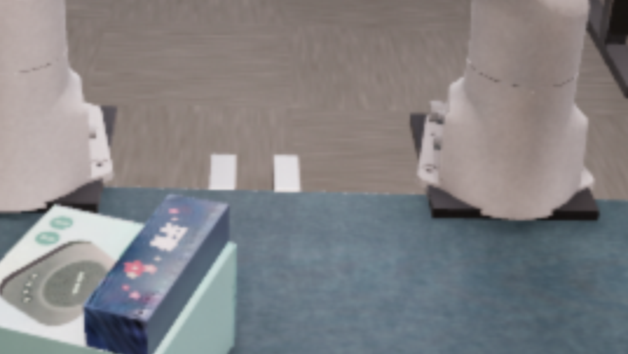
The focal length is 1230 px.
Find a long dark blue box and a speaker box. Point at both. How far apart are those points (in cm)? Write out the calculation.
Long dark blue box: at (167, 254), depth ≈ 90.8 cm
Speaker box: at (29, 308), depth ≈ 89.9 cm
Gap in the image plane ≈ 10.7 cm
Depth gap = 90.8 − 89.9 = 0.9 cm
Total distance = √(gap in the image plane² + depth gap²) = √(10.7² + 0.9²) = 10.7 cm
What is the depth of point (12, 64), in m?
1.124
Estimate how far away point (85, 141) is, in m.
1.209
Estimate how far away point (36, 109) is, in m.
1.155
